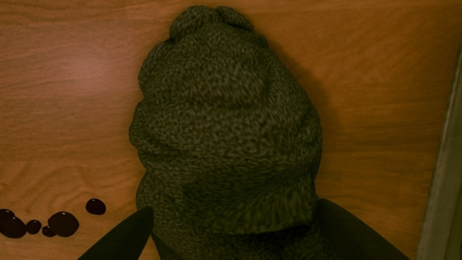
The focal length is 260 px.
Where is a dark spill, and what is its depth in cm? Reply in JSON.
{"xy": [95, 204], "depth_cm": 21.9}
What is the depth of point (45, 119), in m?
0.202
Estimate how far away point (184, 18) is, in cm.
17.4
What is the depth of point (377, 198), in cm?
21.7
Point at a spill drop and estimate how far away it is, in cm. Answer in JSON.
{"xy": [13, 230], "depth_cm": 22.6}
